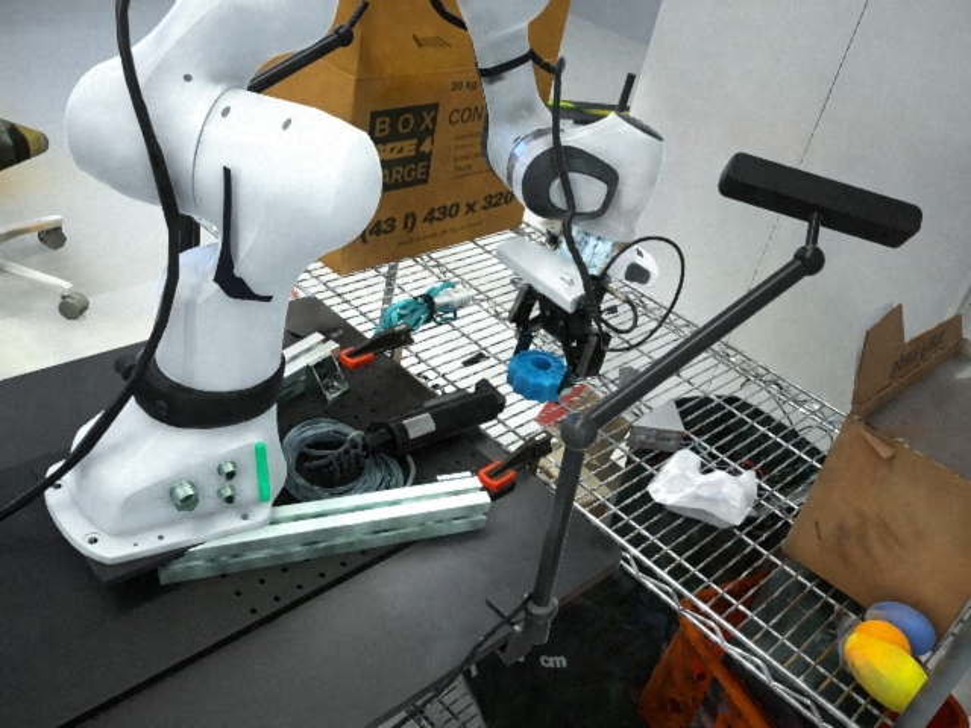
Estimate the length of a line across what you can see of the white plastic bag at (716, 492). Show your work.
Actual size ≈ 12.0 cm
Endpoints: (657, 473), (752, 504)
Size in pixels = sqrt((752 - 657)^2 + (504 - 473)^2) = 100 px
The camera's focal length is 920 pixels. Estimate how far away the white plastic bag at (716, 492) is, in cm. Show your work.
Distance = focal length * actual size / size in pixels = 920 * 12.0 / 100 = 110.4 cm
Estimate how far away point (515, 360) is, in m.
1.198
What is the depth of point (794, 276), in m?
0.793
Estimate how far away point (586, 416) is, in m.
0.780
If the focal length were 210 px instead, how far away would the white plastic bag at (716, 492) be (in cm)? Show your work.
Distance = focal length * actual size / size in pixels = 210 * 12.0 / 100 = 25.2 cm
